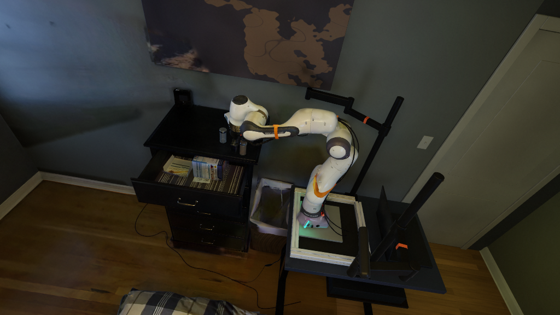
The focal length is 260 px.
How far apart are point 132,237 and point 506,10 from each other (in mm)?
3040

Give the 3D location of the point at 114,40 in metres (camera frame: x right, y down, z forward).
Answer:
(-1.044, -0.740, 1.651)

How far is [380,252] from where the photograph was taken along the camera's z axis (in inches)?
49.21

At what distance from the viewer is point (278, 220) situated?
261.8cm

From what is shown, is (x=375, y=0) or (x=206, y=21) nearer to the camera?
(x=375, y=0)

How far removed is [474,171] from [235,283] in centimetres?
210.6

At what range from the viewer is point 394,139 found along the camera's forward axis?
1.928 meters

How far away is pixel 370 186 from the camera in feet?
7.461

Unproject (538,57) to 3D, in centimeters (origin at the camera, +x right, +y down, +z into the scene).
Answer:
(144.5, -56.0, 146.0)

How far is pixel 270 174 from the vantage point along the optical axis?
2.306 metres

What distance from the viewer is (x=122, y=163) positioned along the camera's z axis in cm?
241.0

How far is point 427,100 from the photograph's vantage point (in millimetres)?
1705

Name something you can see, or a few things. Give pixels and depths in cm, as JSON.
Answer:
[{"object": "printed rectangular box", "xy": [198, 163], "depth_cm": 156.7}, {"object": "small black box", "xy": [180, 96], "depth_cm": 180.7}, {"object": "shallow open box", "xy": [178, 170], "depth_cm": 166.8}, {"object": "open drawer", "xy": [228, 192], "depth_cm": 159.8}]

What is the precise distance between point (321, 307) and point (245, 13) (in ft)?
7.163

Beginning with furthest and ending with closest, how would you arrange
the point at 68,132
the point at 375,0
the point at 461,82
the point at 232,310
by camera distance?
1. the point at 68,132
2. the point at 461,82
3. the point at 232,310
4. the point at 375,0

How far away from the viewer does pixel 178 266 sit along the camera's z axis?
86.74 inches

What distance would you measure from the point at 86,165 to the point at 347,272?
8.581 feet

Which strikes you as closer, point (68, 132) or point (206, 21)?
point (206, 21)
